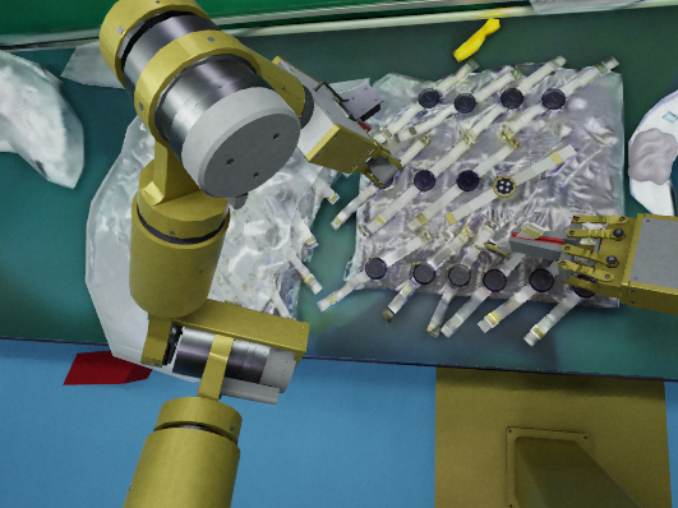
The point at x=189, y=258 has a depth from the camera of 33.5 centimetres.
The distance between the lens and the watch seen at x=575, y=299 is 70.7 centimetres.
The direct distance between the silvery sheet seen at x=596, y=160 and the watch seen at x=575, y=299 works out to 21.9 centimetres.
